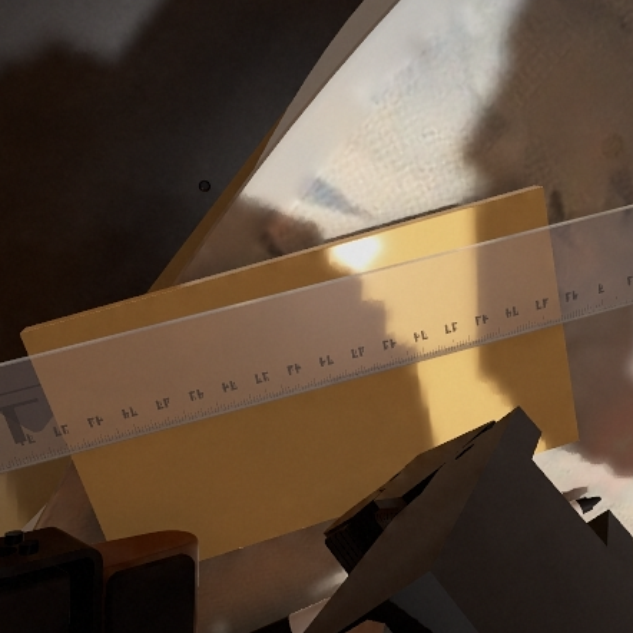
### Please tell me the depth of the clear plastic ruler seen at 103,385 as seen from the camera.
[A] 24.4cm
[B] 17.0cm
[B]

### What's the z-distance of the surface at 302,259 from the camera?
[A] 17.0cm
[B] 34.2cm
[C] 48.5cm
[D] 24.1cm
[A]

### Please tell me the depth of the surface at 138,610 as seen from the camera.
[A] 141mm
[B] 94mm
[A]

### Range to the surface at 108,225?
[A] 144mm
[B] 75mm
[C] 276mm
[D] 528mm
[D]

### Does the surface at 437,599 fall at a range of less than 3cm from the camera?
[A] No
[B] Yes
[A]

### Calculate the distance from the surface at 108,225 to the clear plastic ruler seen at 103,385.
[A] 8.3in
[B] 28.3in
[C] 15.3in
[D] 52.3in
[C]

